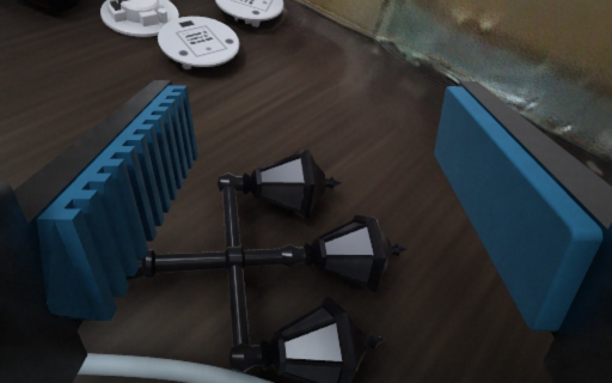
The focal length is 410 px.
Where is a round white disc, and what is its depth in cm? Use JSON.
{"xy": [207, 36], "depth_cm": 20.1}
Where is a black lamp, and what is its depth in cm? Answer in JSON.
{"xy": [359, 255], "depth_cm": 13.1}
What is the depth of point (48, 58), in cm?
18.6
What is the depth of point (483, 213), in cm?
6.4
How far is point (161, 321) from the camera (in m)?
0.13
